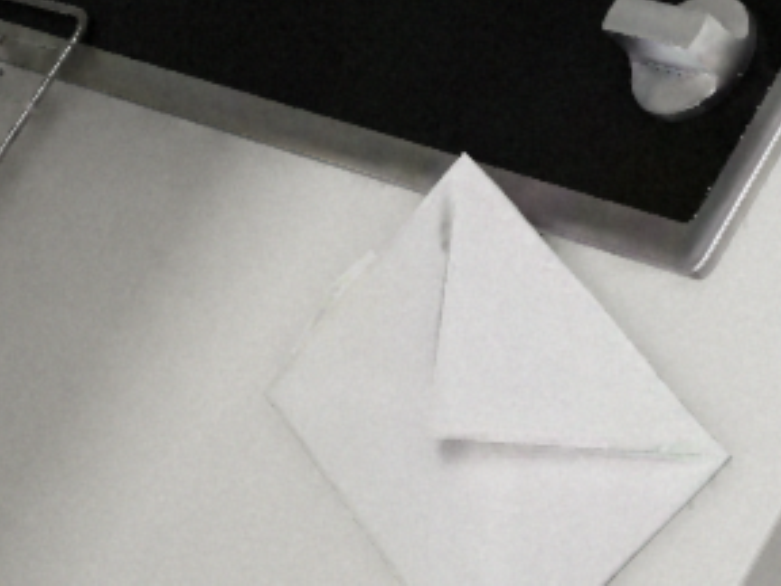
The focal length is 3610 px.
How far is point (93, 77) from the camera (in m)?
1.196
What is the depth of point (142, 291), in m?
1.126
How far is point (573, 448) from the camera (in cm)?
97.0
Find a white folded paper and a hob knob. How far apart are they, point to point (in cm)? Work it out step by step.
White folded paper: at (489, 383), depth ≈ 99.4 cm
Hob knob: at (657, 44), depth ≈ 100.5 cm
Difference across the image ≈ 10.4 cm
Depth difference = 100.5 - 99.4 = 1.1 cm
Total distance = √(difference across the image² + depth difference²) = √(10.4² + 1.1²) = 10.5 cm
